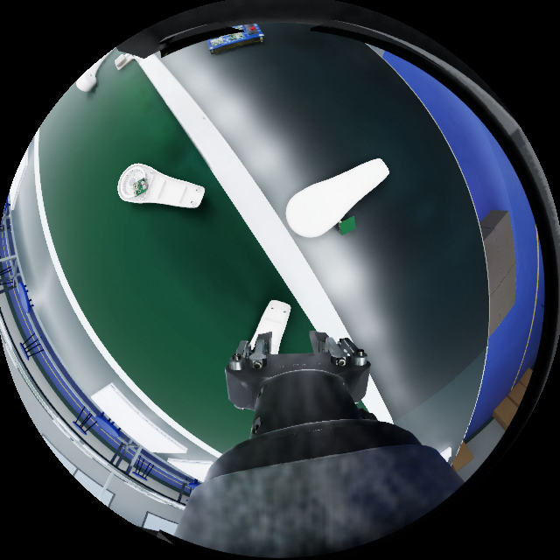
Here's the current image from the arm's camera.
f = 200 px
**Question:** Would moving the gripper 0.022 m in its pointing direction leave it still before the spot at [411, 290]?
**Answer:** yes

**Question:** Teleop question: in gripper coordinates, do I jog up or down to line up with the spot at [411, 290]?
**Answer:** up

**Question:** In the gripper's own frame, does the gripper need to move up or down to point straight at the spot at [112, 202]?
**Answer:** up

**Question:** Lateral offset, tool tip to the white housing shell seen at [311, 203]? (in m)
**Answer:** right by 0.027 m

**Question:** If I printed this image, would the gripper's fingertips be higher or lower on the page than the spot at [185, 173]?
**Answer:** lower

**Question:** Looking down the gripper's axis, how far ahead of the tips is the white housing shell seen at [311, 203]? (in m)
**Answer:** 0.005 m

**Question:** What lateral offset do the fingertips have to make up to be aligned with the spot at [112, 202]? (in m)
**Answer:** left by 0.315 m

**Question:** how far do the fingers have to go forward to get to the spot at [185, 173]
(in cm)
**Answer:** 1.5 cm

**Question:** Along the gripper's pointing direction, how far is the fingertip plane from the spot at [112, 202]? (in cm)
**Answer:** 2.0 cm

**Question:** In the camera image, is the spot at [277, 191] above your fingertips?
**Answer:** yes

